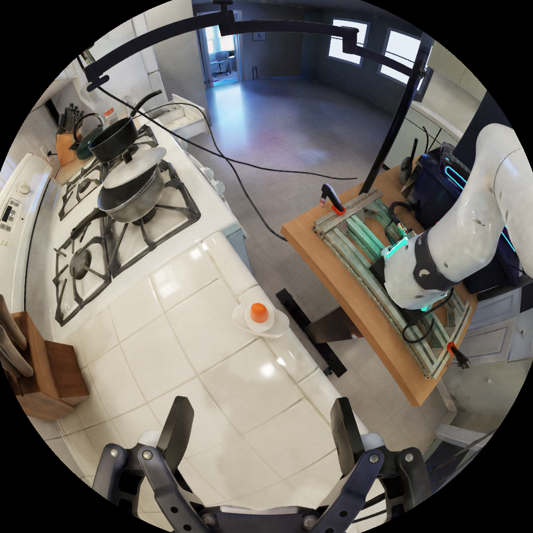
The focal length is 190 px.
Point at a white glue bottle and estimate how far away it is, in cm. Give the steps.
Location: (278, 321)
Edge pixels: (234, 309), (288, 327)
Size in the image = sqrt((288 - 234)**2 + (327 - 309)**2) = 57 px
True size ~ 5.5 cm
Distance from the camera = focal length * true size / size in the image = 190 * 5.5 / 57 = 18.3 cm
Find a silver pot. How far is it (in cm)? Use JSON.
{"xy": [146, 197], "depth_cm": 29.7}
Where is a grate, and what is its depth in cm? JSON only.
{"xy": [102, 240], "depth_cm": 34.4}
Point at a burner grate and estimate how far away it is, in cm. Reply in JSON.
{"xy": [176, 182], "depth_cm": 38.0}
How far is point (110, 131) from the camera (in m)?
0.446
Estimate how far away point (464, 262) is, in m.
0.178
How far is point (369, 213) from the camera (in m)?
0.499
